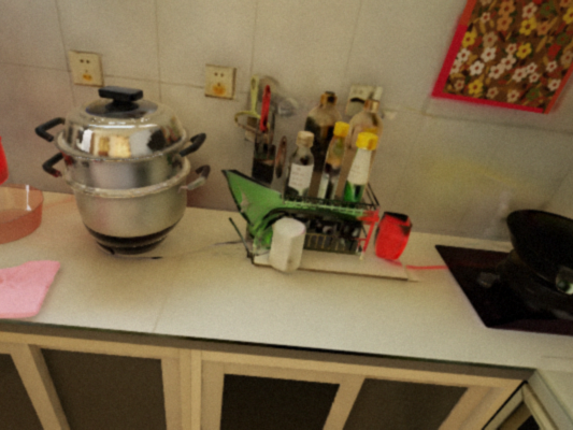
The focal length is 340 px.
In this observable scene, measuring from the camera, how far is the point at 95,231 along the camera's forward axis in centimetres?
81.0

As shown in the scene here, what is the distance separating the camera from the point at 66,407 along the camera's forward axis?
920 mm

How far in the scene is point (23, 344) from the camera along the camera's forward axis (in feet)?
2.415

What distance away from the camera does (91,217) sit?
78.3 cm

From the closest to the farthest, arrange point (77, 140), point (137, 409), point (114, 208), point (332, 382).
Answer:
point (77, 140) < point (114, 208) < point (332, 382) < point (137, 409)

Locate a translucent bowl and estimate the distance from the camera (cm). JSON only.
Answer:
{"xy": [23, 211], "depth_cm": 98.3}

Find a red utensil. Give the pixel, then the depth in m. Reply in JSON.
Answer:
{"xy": [267, 101], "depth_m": 0.861}

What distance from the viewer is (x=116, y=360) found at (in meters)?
0.812

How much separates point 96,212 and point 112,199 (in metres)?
0.062

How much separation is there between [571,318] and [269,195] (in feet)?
2.803

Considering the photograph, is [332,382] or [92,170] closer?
[92,170]

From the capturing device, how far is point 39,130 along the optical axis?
761 millimetres

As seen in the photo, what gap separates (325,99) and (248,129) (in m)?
0.236

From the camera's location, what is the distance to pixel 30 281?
2.432 ft

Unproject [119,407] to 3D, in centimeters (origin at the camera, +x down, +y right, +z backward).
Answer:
(53.3, -46.2, -92.1)

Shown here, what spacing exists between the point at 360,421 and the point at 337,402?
0.547 feet

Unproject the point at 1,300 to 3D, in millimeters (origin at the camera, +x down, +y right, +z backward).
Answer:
(179, -599, -688)

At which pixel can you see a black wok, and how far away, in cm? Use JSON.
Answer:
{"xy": [567, 264], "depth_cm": 102.7}

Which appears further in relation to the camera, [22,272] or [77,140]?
[22,272]

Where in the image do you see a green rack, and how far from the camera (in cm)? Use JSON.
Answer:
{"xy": [261, 208], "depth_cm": 91.6}

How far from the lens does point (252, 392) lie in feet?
2.787

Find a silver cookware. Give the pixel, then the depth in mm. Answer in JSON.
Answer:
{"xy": [91, 125], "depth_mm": 689}

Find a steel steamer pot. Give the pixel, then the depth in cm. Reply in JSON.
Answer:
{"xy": [140, 213], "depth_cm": 78.3}
